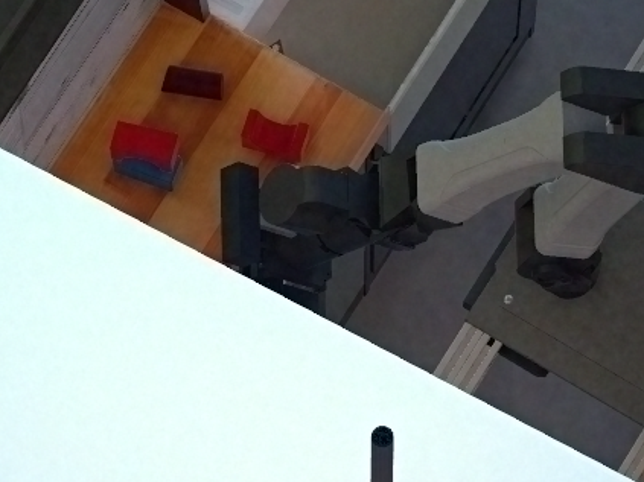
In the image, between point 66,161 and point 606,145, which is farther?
point 66,161

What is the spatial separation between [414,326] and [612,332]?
67.3 cm

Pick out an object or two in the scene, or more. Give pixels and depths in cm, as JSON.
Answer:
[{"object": "red block", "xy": [159, 146], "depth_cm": 448.0}, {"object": "brown cylinder", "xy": [195, 84], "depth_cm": 453.7}]

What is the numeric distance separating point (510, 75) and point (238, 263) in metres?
0.954

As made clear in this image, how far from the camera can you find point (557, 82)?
514.3 centimetres

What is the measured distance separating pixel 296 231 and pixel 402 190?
0.355 feet

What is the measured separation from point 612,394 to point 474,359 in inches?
5.26

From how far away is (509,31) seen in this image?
502.2 centimetres

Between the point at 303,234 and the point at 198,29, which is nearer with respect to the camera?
the point at 303,234

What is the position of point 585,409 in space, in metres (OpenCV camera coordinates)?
(0.280, 0.180, 5.015)

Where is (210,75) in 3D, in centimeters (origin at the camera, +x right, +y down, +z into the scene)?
(-10.7, -16.0, 453.9)

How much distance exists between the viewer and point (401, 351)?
503.9 centimetres

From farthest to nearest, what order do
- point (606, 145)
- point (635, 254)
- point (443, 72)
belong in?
1. point (443, 72)
2. point (635, 254)
3. point (606, 145)

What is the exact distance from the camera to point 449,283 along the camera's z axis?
506.5 cm

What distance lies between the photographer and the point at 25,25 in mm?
4174

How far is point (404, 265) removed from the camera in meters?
5.072

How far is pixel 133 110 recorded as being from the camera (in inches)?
179.39

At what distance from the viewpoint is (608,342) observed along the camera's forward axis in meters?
4.395
